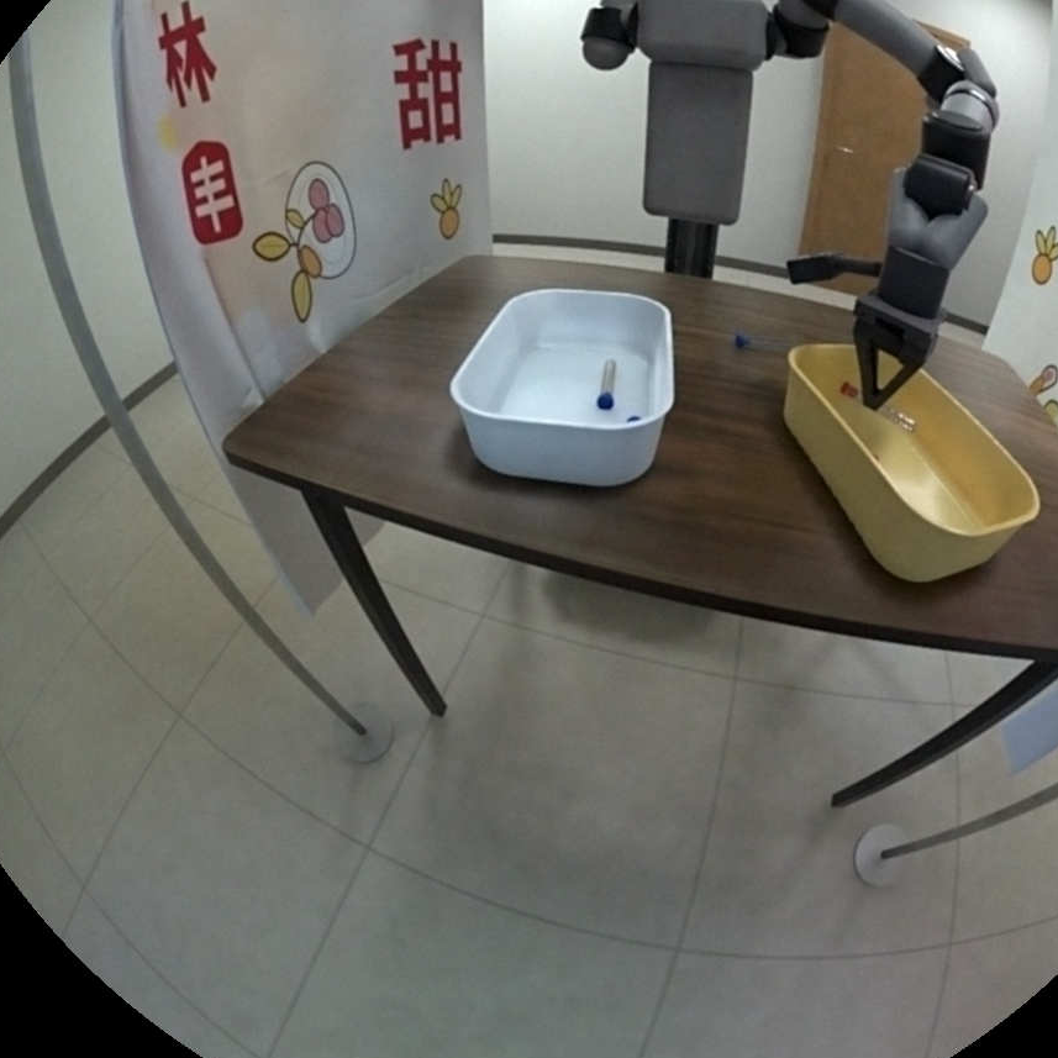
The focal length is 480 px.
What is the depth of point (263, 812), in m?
0.67
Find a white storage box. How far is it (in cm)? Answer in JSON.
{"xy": [546, 351], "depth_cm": 51.4}
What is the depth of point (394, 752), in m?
0.82
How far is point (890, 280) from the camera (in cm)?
29.8
